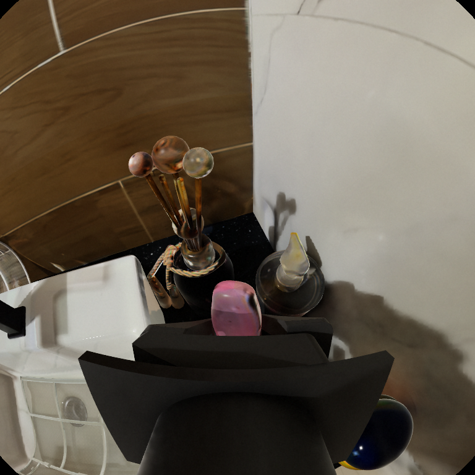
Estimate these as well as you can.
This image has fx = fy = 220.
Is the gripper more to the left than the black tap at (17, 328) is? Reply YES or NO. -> NO.
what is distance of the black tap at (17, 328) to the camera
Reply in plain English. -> The black tap at (17, 328) lies at roughly 169 millimeters from the camera.
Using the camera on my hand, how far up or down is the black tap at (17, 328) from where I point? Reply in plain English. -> On the wrist cam picture, the black tap at (17, 328) is away from where the fingers aim, vertically, by 55 millimeters down.
